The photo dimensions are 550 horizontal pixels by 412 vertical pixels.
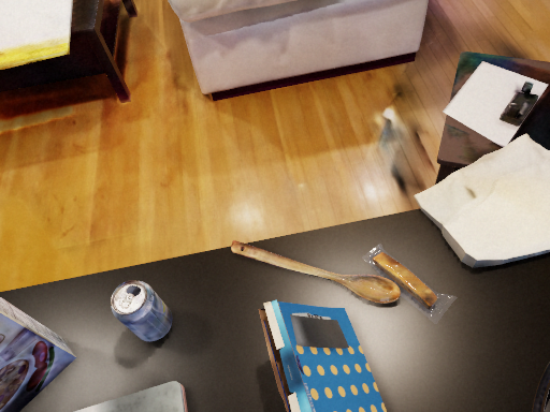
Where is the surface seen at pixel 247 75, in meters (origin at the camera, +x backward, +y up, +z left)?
(-2.056, 0.603, 0.127)

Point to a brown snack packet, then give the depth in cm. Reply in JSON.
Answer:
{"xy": [421, 292], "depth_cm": 71.4}

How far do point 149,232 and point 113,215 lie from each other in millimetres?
196

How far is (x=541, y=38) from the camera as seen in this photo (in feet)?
7.12

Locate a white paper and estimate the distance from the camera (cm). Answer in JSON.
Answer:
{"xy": [476, 96], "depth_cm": 138.6}

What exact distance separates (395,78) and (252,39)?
712 mm

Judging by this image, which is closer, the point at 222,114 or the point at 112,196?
the point at 112,196

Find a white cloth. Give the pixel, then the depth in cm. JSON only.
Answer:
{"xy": [498, 205], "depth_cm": 78.7}

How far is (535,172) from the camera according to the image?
818 millimetres

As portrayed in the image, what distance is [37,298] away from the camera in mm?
811

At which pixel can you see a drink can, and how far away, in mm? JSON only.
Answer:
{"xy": [146, 311], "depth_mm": 658}

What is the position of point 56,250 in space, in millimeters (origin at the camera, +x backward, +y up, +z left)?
(-1781, -178, 874)

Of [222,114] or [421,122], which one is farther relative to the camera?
[222,114]

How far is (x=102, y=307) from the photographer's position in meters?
0.79

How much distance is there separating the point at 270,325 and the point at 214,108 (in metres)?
1.70

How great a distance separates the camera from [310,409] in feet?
1.73

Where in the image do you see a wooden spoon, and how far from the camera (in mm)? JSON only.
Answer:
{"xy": [358, 285], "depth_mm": 751}

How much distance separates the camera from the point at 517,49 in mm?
2142

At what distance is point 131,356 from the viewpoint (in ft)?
2.40

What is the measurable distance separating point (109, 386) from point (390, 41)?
73.25 inches

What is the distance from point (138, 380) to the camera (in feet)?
2.33

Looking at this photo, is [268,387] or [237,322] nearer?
[268,387]

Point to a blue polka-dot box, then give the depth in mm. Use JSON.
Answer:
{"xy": [299, 350], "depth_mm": 575}
